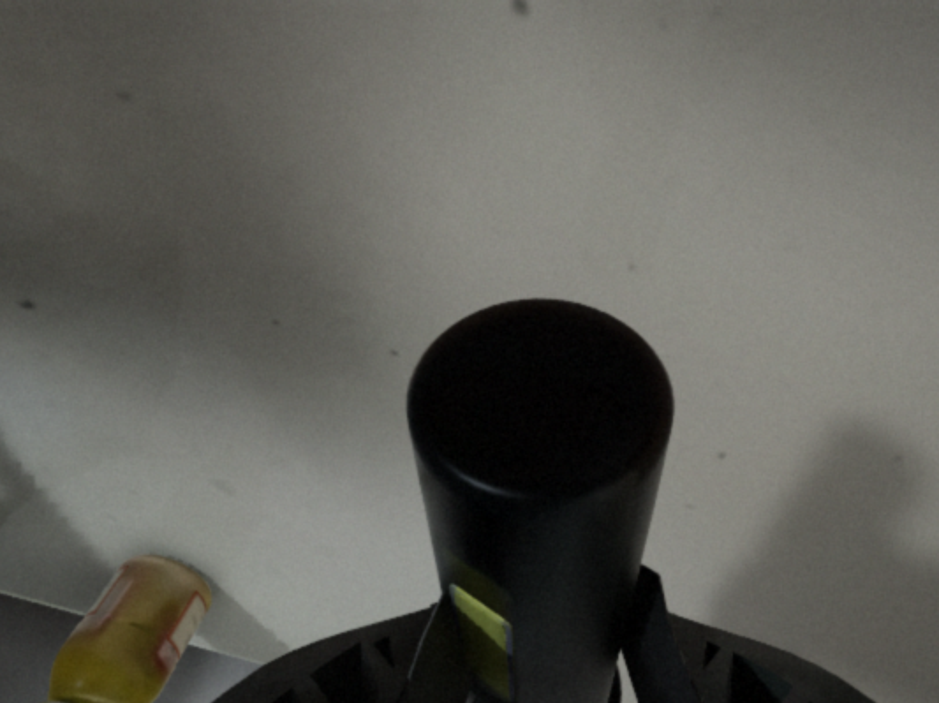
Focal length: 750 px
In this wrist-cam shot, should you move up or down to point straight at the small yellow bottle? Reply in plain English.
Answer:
Shift down.
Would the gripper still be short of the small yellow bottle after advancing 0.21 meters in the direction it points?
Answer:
No
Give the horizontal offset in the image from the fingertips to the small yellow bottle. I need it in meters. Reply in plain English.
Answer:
From here, 0.16 meters to the left.
